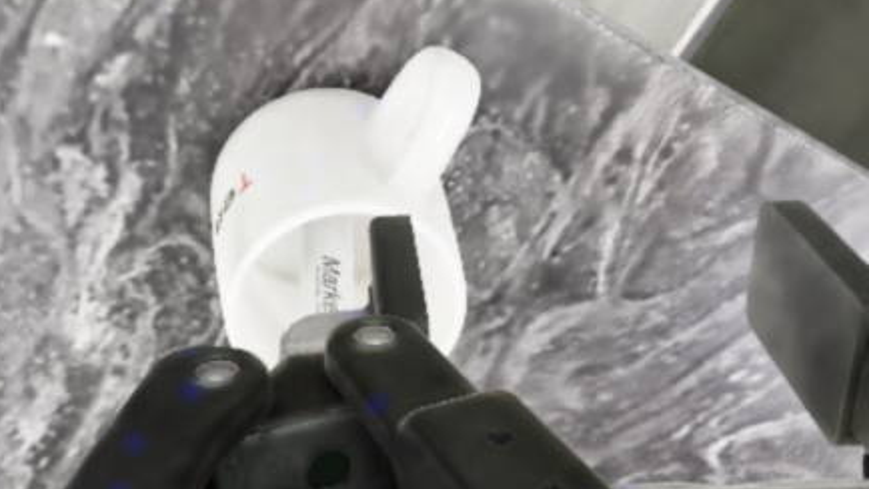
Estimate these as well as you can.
How far must I translate sideways so my jaws align with the surface at column 687, row 129? Right: 11.3 cm
What's the along-axis gap between the gripper tips and the surface at column 687, row 129? 30.2 cm
